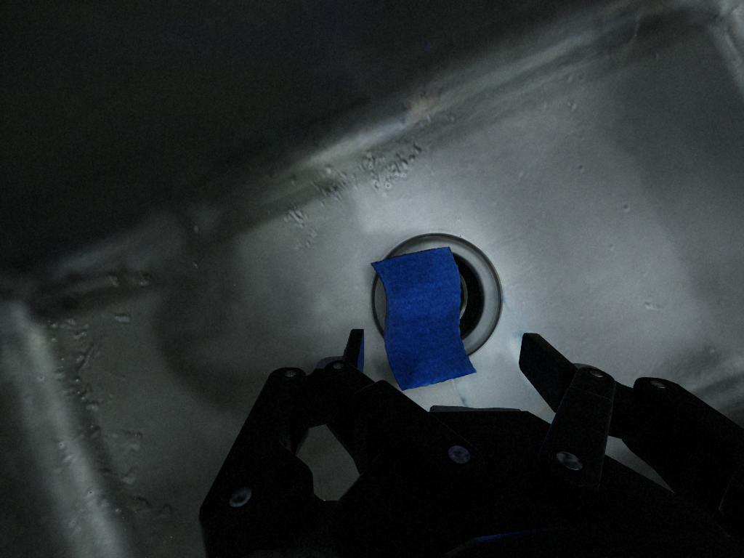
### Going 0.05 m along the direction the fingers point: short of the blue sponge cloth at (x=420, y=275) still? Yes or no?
Yes

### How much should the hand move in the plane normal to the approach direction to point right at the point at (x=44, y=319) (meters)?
To center the point at (x=44, y=319) on the tool axis, the gripper moves 0.33 m to the left and 0.02 m down.

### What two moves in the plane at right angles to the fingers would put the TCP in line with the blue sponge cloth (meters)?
The sideways and vertical offset from the gripper's axis to the blue sponge cloth is 0.00 m to the left and 0.02 m up.

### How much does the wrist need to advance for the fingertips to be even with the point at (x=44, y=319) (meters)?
Projected onto the approach axis, the distance from the fingertips to the point at (x=44, y=319) comes to 0.06 m.

